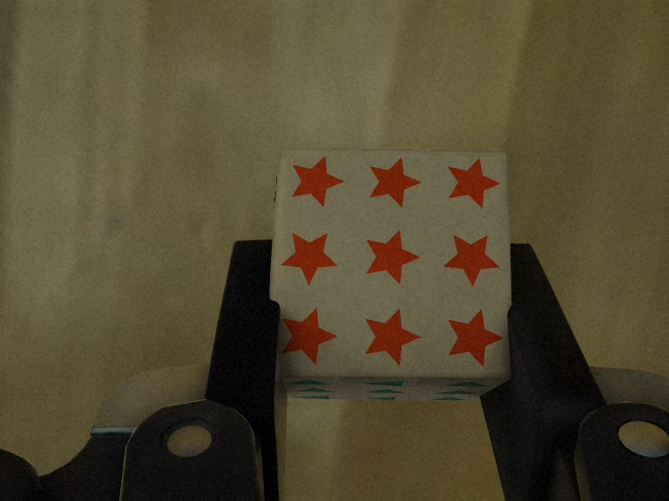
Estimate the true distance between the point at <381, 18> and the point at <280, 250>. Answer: 8.7 cm
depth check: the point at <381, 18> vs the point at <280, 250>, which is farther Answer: the point at <381, 18>
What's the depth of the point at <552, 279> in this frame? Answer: 17.8 cm
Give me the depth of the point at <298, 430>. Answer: 18.4 cm
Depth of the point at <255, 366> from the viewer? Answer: 8.4 cm
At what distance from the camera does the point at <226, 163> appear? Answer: 17.1 cm
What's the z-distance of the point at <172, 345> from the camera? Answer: 17.9 cm
